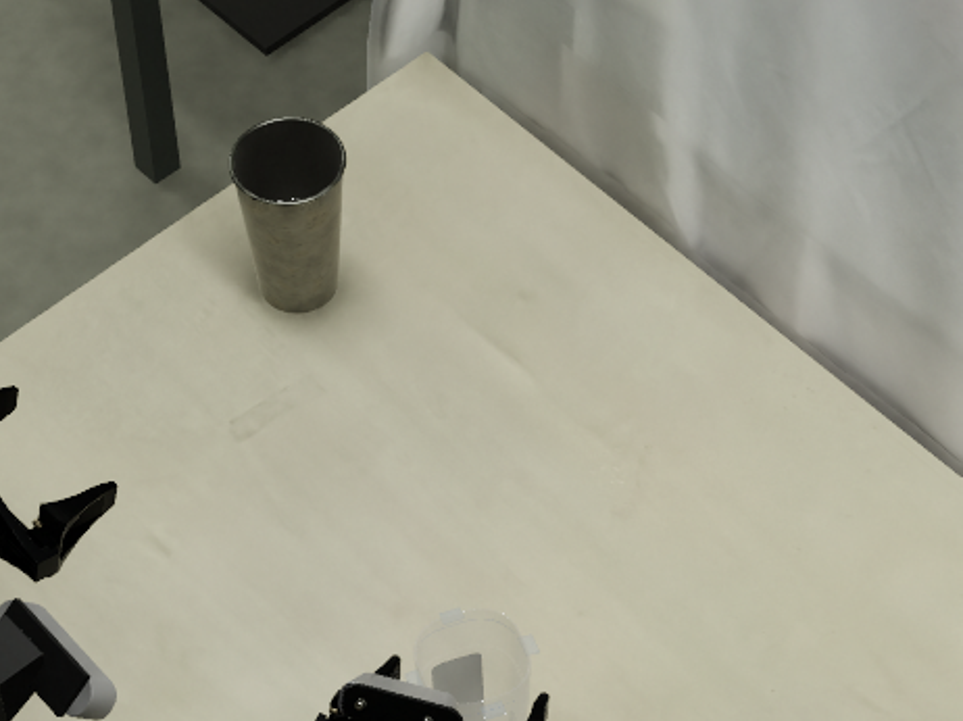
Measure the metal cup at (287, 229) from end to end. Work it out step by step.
Physical size ~ 15.6 cm
Edge pixels: (287, 117), (287, 312)
Apparent size = 312 - 117 = 195 px
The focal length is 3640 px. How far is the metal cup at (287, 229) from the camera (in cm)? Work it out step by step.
Depth = focal length * physical size / apparent size = 3640 * 15.6 / 195 = 291.2 cm
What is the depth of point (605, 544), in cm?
266.9
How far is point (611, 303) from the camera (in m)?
2.797
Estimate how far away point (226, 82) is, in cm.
397.0
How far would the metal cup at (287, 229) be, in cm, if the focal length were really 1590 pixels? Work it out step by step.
Depth = focal length * physical size / apparent size = 1590 * 15.6 / 195 = 127.2 cm
